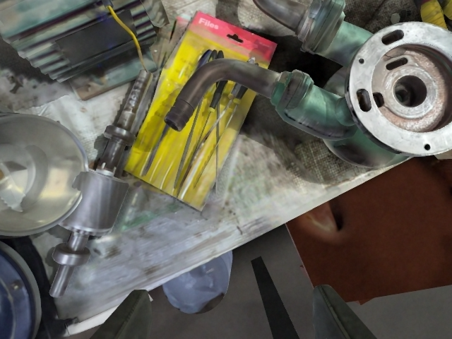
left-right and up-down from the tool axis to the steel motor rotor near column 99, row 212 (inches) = 5 left; 3 down
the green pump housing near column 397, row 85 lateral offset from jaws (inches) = 6 right
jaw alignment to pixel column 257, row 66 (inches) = 1 right; 2 up
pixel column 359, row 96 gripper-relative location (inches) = 5 right; 1 up; 7 forward
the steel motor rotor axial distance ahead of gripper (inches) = 6
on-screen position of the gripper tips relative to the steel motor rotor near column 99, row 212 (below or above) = below
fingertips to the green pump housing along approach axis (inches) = 8
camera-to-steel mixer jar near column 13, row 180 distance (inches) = 11
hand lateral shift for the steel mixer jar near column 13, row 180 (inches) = 9 left
